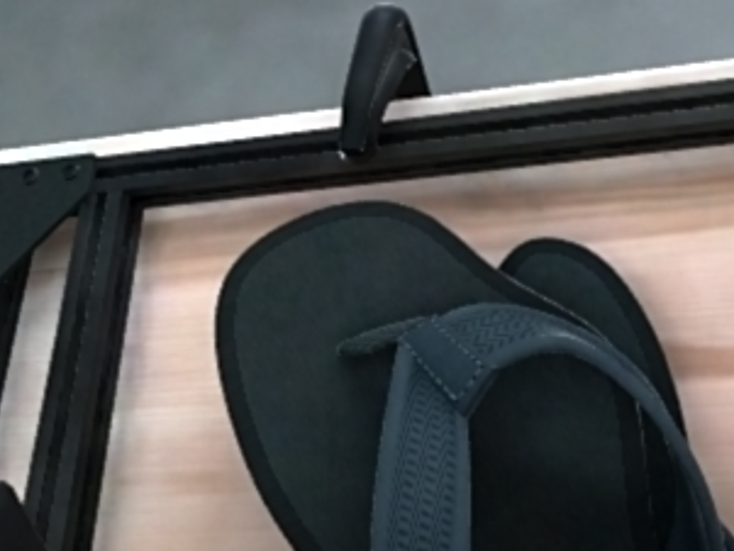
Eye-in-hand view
Input: Give me the range from the camera to point (232, 547). Report lengths in cm.
Output: 27.9
Input: I want to know how far point (47, 315) is from the camera. Report lengths in cm.
Output: 34.0
Input: What's the range from the camera to point (35, 179) (cm)?
Output: 33.9
Input: Estimate depth: point (220, 113). Report lengths in cm.
Output: 143.4
